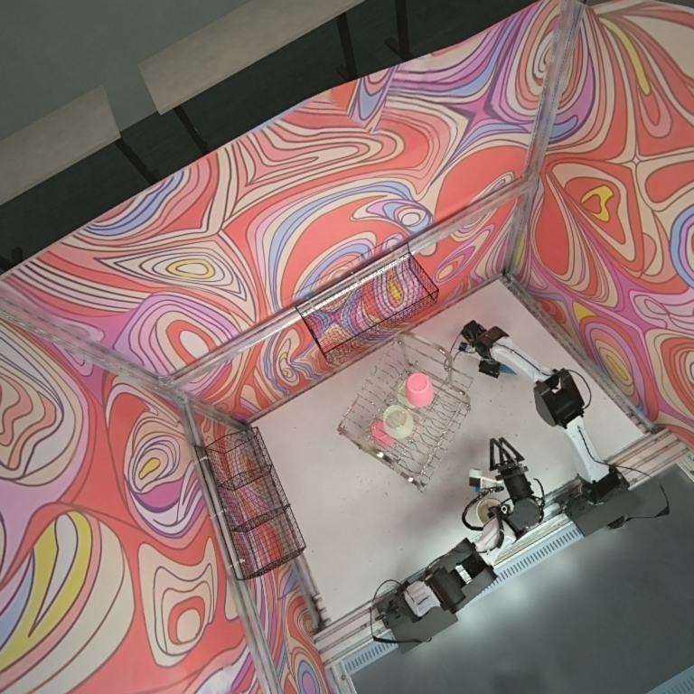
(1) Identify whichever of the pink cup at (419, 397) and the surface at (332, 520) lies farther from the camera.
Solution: The surface at (332, 520).
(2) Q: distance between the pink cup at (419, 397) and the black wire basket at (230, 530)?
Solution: Roughly 0.577 meters.
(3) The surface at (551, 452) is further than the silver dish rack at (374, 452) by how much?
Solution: Roughly 0.280 meters.
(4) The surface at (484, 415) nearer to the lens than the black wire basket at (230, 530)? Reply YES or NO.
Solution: NO.
